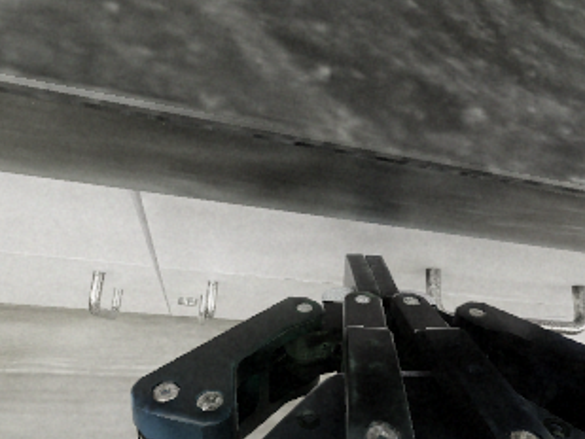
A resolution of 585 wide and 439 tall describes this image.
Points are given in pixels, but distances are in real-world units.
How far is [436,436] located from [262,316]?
5.3 centimetres

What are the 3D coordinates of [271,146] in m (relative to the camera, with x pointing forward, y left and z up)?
(0.075, 0.004, 0.013)

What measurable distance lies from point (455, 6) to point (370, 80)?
0.098 ft

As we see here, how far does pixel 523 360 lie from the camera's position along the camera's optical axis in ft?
0.371

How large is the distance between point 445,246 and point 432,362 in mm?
89

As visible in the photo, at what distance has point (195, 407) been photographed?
7.9 centimetres

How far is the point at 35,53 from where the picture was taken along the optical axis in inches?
2.45

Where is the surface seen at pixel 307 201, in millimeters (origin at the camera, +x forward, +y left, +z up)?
(102, -4, 4)

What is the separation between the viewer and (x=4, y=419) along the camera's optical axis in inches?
28.94

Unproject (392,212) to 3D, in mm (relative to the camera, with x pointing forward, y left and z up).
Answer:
(106, -26, 1)

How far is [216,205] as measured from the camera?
0.453ft

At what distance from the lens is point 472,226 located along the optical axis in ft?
0.371

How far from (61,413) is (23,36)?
0.902 m

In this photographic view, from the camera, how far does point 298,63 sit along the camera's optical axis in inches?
2.93

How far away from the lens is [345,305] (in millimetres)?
120

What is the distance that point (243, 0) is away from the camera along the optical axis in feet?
0.246
